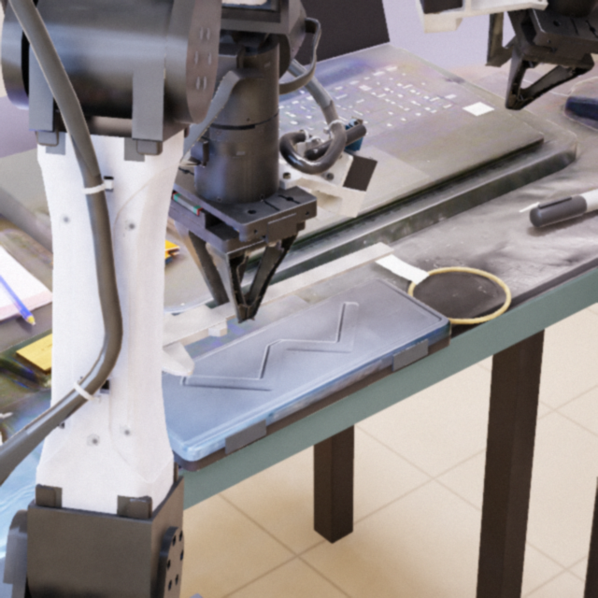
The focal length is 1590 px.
Looking at this photo, what's the depth of the flat grey case at (316, 373), in cm? Use a full sentence. The flat grey case at (316, 373) sits 115 cm from the camera.
Which object has the greater depth, the blue pencil at (7, 290) or point (192, 191)? Use a full sentence. Checking the blue pencil at (7, 290) against point (192, 191), the farther from the camera turns out to be the blue pencil at (7, 290).
Which has the lower depth value, point (75, 346) or point (491, 18)? Use a full sentence. In this photo, of point (75, 346) and point (491, 18), the one closer to the camera is point (75, 346).
I'd like the distance from the camera to point (409, 302). I need it in cm. Use a full sentence. Point (409, 302) sits 123 cm from the camera.
Tell me the distance between the camera and point (214, 385). I need it in cm. Use a full sentence. Seen from the camera, point (214, 385) lies at a depth of 114 cm.
Quick one: point (485, 191) or point (268, 420), which is farther out from the camera? Use a full sentence. Comparing how far point (268, 420) and point (485, 191) are from the camera, the farther is point (485, 191).
In three-dimensional space, how far apart are the flat grey case at (316, 373) and the blue pencil at (7, 290), in cm? Use a full sentence. The actual distance between the flat grey case at (316, 373) and the blue pencil at (7, 290) is close to 28 cm.
